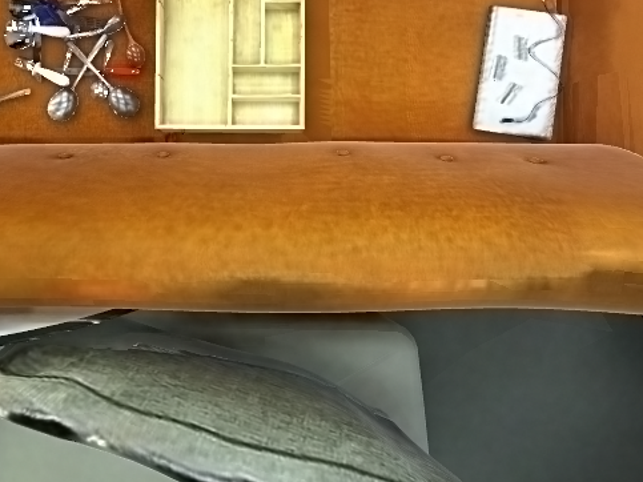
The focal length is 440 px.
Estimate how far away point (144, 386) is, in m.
0.564
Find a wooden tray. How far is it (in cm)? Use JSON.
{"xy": [204, 87], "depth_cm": 91.9}
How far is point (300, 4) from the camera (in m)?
0.899
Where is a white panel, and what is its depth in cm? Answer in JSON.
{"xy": [530, 83], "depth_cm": 103.0}
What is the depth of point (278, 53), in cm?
91.9
